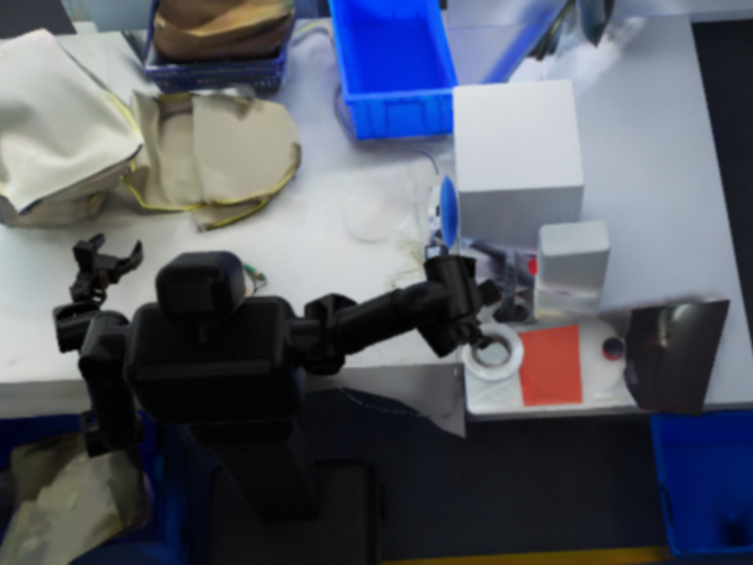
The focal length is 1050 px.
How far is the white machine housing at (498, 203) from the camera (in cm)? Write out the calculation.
True size ≈ 32.9 cm
Edge pixels: (439, 207), (583, 198)
Size in pixels = √((583 − 439)² + (207 − 198)²) = 144 px
Depth = focal length × true size ÷ size in pixels = 1050 × 32.9 ÷ 144 = 239.9 cm
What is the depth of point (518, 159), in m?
2.277
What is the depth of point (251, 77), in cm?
301.0
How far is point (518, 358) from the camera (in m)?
2.458
